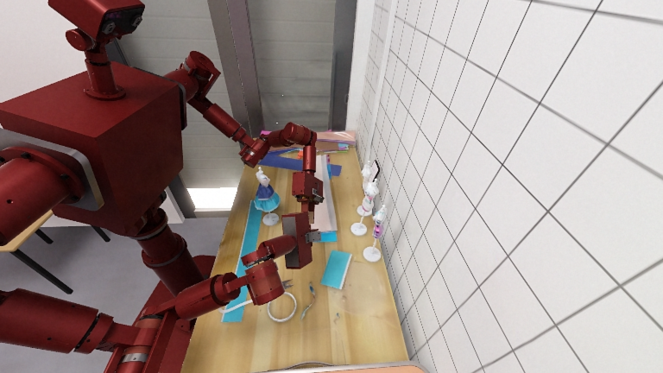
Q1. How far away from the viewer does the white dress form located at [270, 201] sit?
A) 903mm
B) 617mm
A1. A

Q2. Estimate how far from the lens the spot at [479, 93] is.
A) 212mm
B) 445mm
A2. B

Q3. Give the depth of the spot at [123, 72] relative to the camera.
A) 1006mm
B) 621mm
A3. B

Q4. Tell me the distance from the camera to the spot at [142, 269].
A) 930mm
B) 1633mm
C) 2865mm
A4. B

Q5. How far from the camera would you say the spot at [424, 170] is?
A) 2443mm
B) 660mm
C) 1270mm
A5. B

